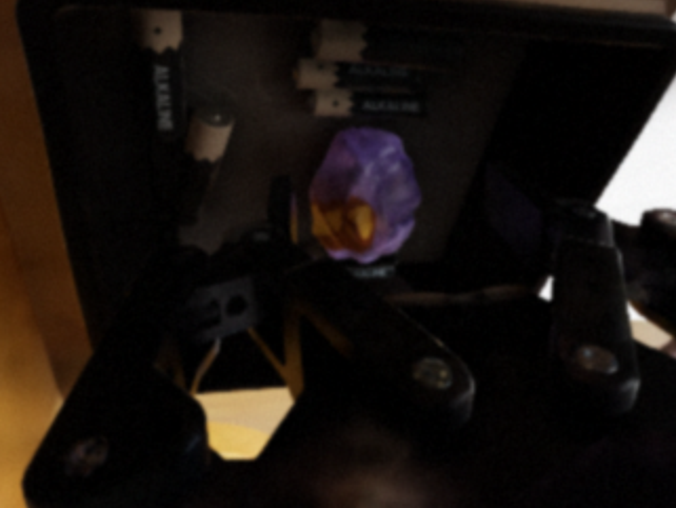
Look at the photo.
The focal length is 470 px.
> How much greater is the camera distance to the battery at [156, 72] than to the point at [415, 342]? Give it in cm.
5.0
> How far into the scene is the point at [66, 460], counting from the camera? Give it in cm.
7.5
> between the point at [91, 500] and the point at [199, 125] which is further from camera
point at [199, 125]
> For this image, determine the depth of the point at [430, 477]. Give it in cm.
7.4
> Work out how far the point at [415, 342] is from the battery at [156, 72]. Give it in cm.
11.0
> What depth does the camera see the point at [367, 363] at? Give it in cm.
8.4
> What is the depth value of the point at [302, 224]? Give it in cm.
21.9
